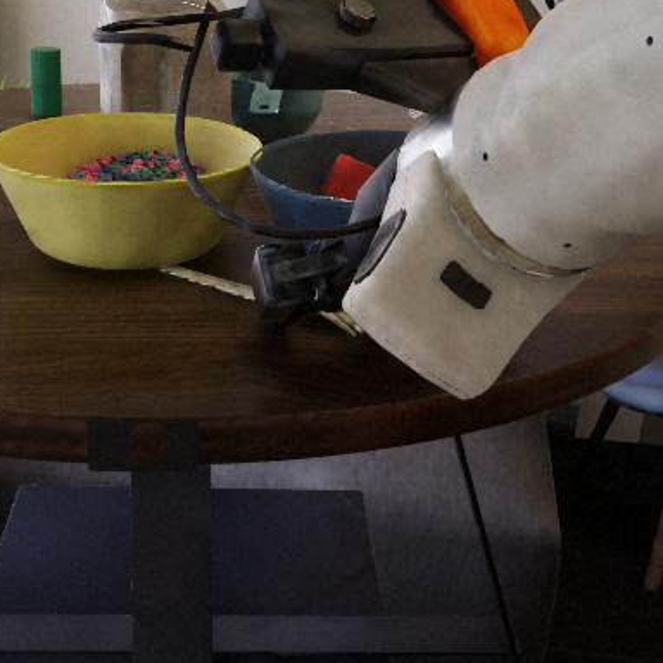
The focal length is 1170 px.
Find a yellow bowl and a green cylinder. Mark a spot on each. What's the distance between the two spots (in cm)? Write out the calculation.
Yellow bowl: at (133, 213), depth ≈ 67.8 cm
Green cylinder: at (47, 80), depth ≈ 108.0 cm
Offset in the image plane ≈ 18.9 cm
Depth offset = 108.0 − 67.8 = 40.2 cm
Total distance = √(offset in the image plane² + depth offset²) = √(18.9² + 40.2²) = 44.4 cm
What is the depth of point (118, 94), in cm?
91.7
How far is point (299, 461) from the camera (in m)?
1.840
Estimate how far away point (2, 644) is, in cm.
103.4
